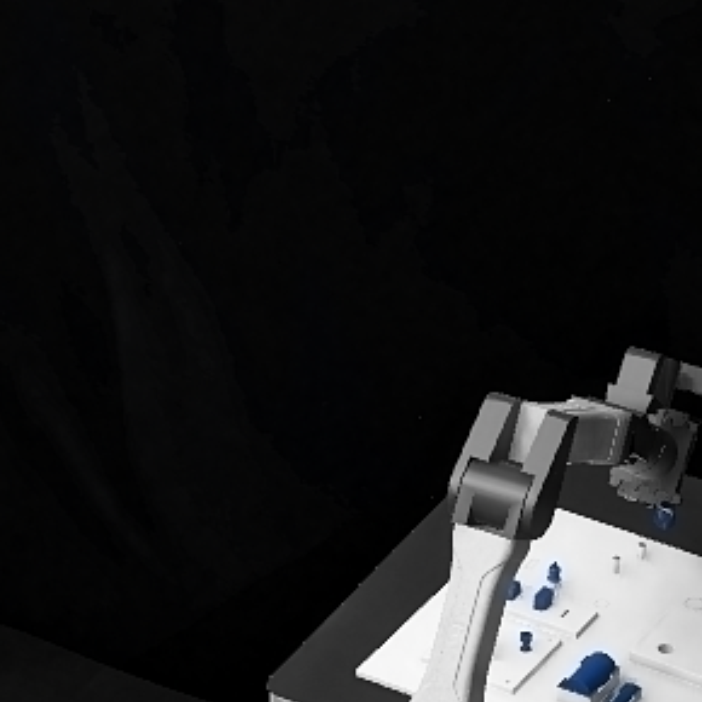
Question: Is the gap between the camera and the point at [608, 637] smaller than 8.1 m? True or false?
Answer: True.

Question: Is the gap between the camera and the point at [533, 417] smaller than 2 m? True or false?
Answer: False.

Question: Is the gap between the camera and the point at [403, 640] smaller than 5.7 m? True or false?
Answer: True.

